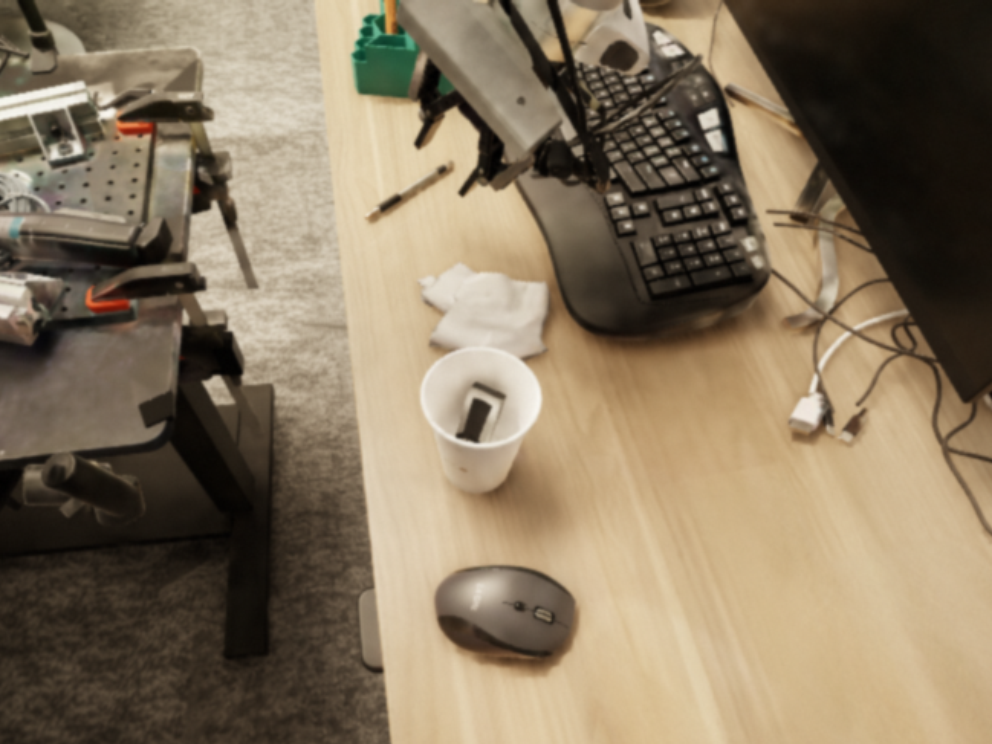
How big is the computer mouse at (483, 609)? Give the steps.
Actual size ≈ 10.5 cm
Edge pixels: (434, 606), (572, 615)
Size in pixels = √((572 - 434)² + (615 - 606)²) = 138 px
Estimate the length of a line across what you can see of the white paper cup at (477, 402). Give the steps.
Actual size ≈ 11.0 cm
Edge pixels: (443, 468), (505, 351)
Size in pixels = √((505 - 443)² + (468 - 351)²) = 132 px
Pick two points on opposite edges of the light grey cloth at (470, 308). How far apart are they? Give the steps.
Actual size ≈ 12.5 cm
Edge pixels: (422, 301), (545, 319)
Size in pixels = √((545 - 422)² + (319 - 301)²) = 124 px
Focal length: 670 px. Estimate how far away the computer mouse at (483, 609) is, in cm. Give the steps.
Distance from the camera = focal length × actual size / size in pixels = 670 × 10.5 / 138 = 51.0 cm
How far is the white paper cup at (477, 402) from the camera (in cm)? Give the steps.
Distance from the camera = focal length × actual size / size in pixels = 670 × 11.0 / 132 = 55.8 cm
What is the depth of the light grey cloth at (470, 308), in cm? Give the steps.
Distance from the camera = focal length × actual size / size in pixels = 670 × 12.5 / 124 = 67.5 cm
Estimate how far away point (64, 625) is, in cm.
123.4
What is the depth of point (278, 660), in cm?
121.2
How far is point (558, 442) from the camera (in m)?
0.596
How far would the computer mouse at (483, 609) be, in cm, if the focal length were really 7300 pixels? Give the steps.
Distance from the camera = focal length × actual size / size in pixels = 7300 × 10.5 / 138 = 555.4 cm
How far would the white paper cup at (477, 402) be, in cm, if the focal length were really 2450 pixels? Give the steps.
Distance from the camera = focal length × actual size / size in pixels = 2450 × 11.0 / 132 = 204.2 cm
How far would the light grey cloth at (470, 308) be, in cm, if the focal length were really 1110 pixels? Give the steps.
Distance from the camera = focal length × actual size / size in pixels = 1110 × 12.5 / 124 = 111.9 cm
